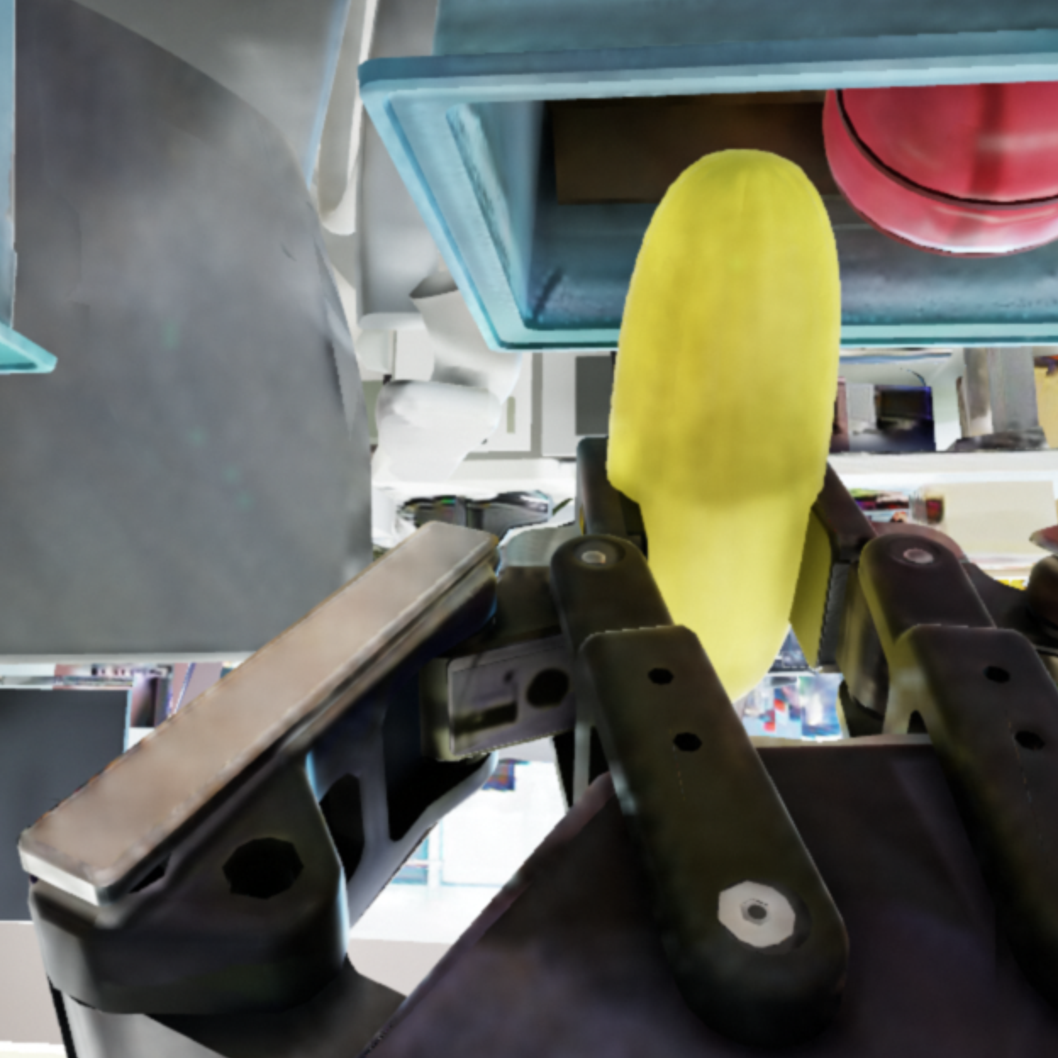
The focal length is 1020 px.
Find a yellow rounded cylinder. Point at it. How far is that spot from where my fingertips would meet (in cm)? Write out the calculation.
Where the fingertips would meet: pixel (691, 481), depth ≈ 17.1 cm
Yellow rounded cylinder: pixel (704, 292), depth ≈ 12.5 cm
Forward = object depth − fingertip depth = 12.5 − 17.1 = -4.6 cm
Right of the fingertips ≈ -0.5 cm
Down from the fingertips ≈ -2.6 cm
Distance = √(forward² + right² + down²) = √((-4.6)² + (-0.5)² + (-2.6)²) = 5.3 cm
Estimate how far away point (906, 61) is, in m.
0.103
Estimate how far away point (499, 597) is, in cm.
12.5
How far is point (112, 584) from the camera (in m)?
0.337
